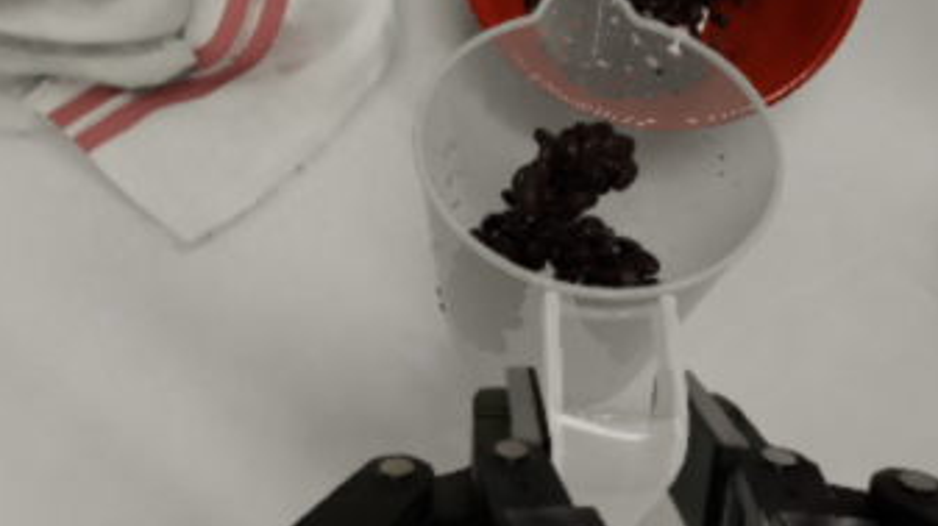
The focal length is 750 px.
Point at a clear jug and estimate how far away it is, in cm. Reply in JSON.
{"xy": [700, 132], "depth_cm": 19.6}
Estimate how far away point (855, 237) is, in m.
0.334
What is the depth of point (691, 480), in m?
0.138
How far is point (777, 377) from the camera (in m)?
0.327
